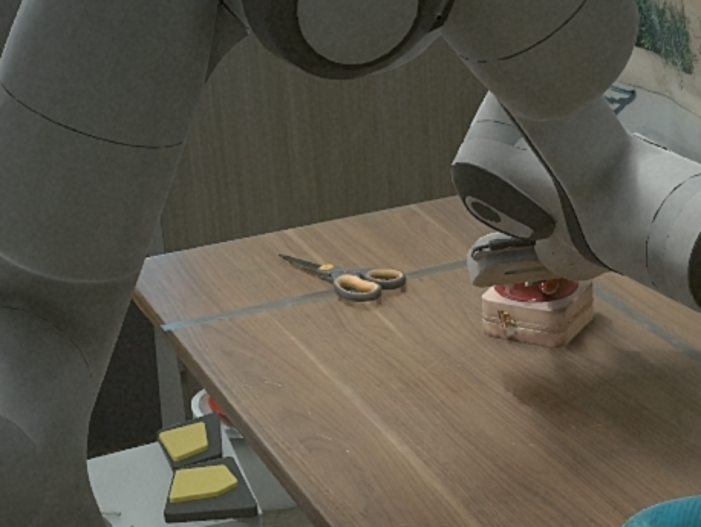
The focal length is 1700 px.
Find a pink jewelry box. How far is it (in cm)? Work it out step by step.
Location: (519, 325)
Endpoints: (482, 320), (593, 311)
Size in the image = √((593 - 482)² + (320 - 311)²) = 111 px
Actual size ≈ 12.6 cm
Distance = focal length × actual size / size in the image = 1700 × 12.6 / 111 = 193.0 cm
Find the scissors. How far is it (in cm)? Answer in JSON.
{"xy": [374, 284], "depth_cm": 196.2}
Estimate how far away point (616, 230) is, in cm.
121.0
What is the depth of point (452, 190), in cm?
366.5
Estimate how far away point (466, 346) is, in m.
1.844
